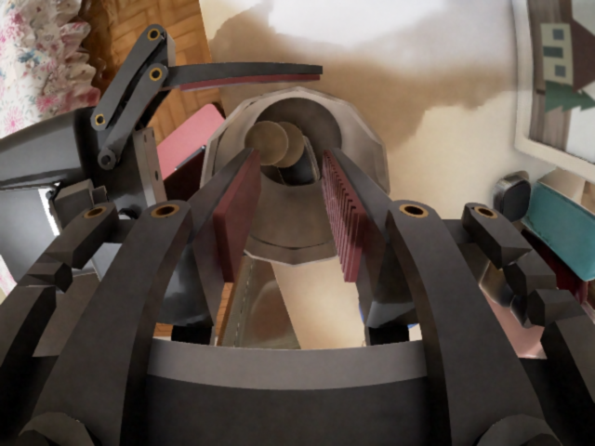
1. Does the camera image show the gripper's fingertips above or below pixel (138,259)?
above
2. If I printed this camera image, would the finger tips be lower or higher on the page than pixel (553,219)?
higher
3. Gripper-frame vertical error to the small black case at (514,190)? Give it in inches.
down 0.9 inches
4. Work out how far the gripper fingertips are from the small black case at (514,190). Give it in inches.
8.3 inches
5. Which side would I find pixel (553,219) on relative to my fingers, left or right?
right
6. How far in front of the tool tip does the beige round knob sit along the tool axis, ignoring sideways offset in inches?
1.0 inches
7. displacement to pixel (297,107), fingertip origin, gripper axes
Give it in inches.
right 0.1 inches, up 1.1 inches and forward 2.5 inches
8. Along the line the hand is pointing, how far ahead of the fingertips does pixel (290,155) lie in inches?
1.6 inches
